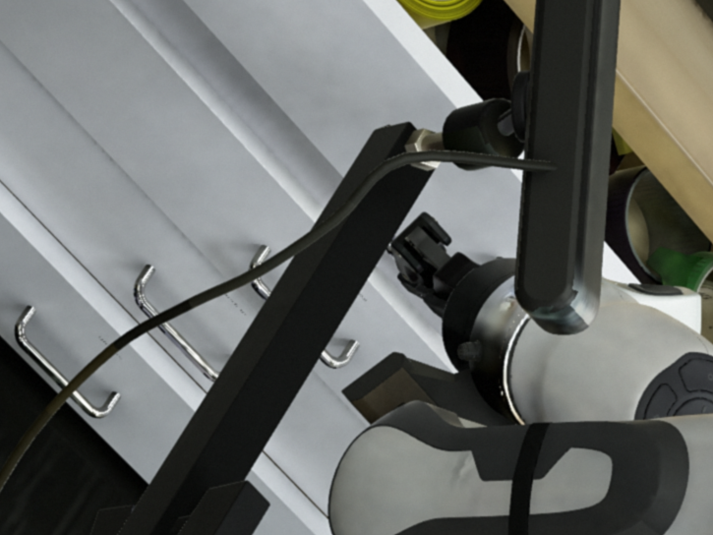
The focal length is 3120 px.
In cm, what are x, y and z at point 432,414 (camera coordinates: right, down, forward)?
(3.8, 7.3, 155.1)

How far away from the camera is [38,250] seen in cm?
234.2

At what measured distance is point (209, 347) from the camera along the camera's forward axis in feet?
7.771

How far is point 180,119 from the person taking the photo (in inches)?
83.96

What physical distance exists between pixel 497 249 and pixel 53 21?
1.207 ft

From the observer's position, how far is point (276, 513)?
2484 mm

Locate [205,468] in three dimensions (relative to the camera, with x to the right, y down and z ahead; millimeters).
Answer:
(-57, 75, 1164)

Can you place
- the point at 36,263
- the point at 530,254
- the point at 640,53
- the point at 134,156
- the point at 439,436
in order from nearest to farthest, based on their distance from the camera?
the point at 530,254
the point at 439,436
the point at 640,53
the point at 134,156
the point at 36,263

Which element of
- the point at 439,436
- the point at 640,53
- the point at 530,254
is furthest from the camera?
the point at 640,53

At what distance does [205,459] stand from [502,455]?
0.344 m

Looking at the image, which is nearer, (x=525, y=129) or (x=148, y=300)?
(x=525, y=129)

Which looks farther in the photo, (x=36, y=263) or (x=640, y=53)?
(x=36, y=263)

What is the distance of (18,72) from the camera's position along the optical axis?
2199 millimetres

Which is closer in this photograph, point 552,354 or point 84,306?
point 552,354

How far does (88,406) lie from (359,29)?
0.672 meters

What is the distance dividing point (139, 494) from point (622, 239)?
0.806 meters

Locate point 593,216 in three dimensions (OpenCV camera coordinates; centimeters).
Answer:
(9.0, -1.9, 118.0)

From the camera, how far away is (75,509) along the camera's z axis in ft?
8.728

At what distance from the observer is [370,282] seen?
2177 mm

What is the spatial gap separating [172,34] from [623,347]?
613mm

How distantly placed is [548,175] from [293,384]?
0.127 m

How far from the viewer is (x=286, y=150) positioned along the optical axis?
2.118 meters

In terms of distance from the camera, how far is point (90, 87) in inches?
84.90
